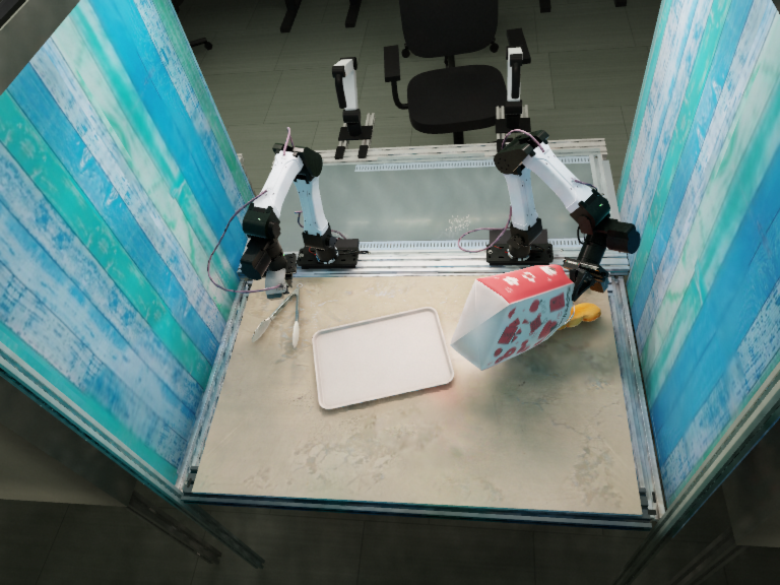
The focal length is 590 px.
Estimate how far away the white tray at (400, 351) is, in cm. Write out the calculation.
Real size ≈ 37.9 cm
Opposite edges: (314, 372), (445, 343)
Size in the image = √((445 − 314)² + (372 − 343)²) = 134 px
Depth = focal length × real size / size in the image = 590 × 37.9 / 134 = 166.9 cm
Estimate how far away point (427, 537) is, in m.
2.081
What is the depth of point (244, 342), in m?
1.763
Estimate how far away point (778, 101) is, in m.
0.854
